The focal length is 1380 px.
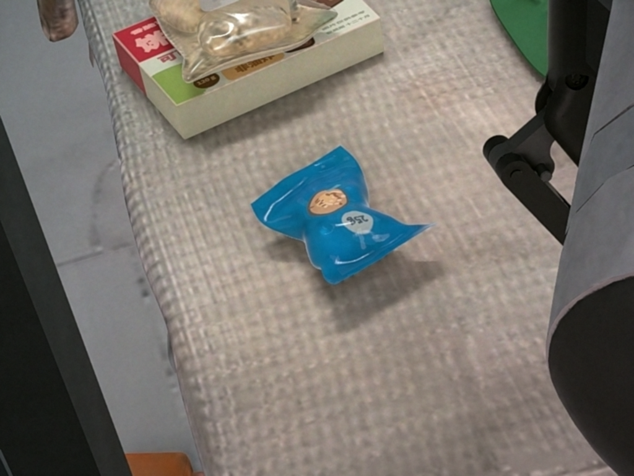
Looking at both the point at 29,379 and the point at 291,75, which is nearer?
the point at 291,75

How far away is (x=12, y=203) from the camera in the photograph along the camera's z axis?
0.931 m

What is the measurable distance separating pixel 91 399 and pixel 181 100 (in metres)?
0.332

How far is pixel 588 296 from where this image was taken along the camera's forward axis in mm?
263

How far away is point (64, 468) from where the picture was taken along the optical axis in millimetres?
1027

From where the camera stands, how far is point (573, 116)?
0.528 metres

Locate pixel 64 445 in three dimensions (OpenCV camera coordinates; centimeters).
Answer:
(-18.4, 15.1, 101.0)

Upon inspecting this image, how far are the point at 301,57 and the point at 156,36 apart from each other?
0.338 ft

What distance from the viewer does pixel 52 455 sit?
1.015 m

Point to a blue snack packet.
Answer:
(298, 209)

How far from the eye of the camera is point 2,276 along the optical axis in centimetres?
89.0

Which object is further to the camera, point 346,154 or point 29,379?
point 29,379

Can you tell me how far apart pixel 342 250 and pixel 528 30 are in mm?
238

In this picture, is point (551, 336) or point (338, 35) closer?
point (551, 336)

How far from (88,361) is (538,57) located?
475 mm

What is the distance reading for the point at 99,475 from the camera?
1.041 metres

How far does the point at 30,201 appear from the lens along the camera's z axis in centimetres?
102.3

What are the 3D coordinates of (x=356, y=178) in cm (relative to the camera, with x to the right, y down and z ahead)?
(2.3, -3.4, 79.7)
